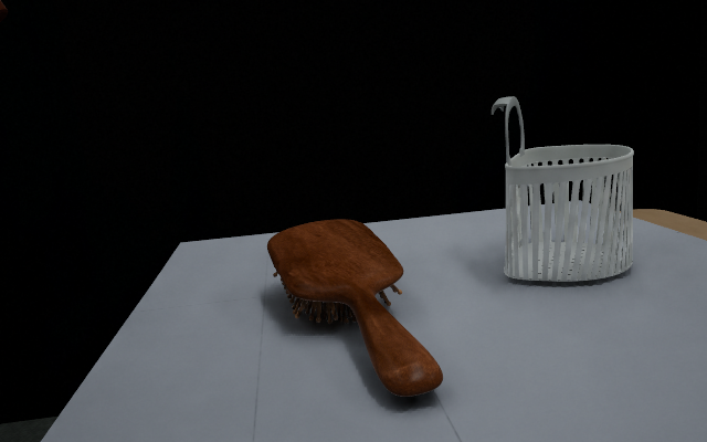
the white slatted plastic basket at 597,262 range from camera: 0.46 m
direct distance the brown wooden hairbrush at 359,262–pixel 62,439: 0.21 m
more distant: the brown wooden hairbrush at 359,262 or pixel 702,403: the brown wooden hairbrush at 359,262
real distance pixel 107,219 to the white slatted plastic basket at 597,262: 1.38 m
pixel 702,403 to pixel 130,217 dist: 1.49 m
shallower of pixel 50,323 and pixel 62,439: pixel 62,439
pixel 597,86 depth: 1.68 m
